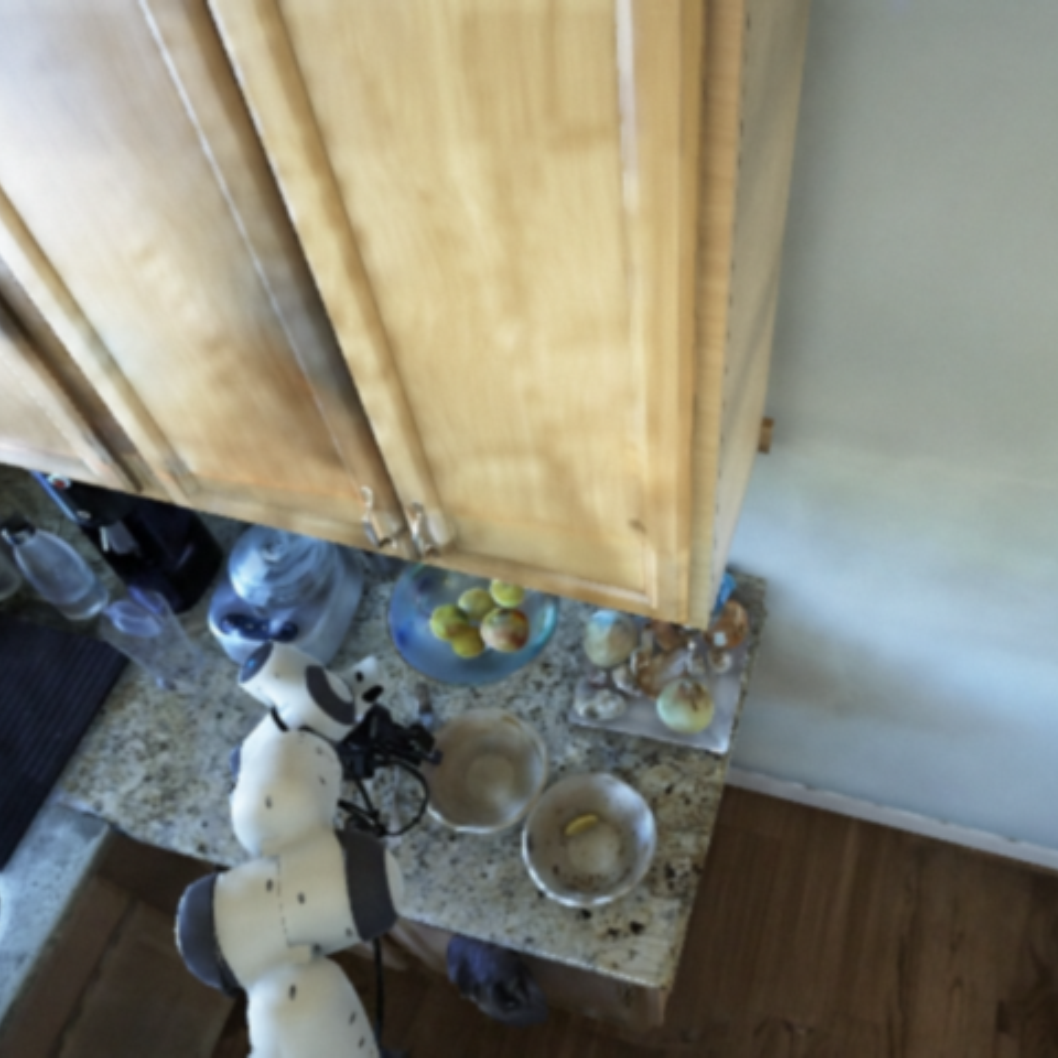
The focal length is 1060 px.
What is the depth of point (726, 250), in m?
0.81
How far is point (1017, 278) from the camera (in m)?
1.15
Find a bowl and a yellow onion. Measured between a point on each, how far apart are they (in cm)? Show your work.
Bowl: at (481, 787), depth ≈ 171.4 cm
Yellow onion: at (602, 635), depth ≈ 175.6 cm
Gap in the image plane ≈ 31.0 cm
Depth gap = 175.6 - 171.4 = 4.2 cm
Total distance = √(gap in the image plane² + depth gap²) = √(31.0² + 4.2²) = 31.3 cm
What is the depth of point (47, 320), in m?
1.12
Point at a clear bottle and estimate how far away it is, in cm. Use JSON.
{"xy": [34, 560], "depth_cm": 170.0}
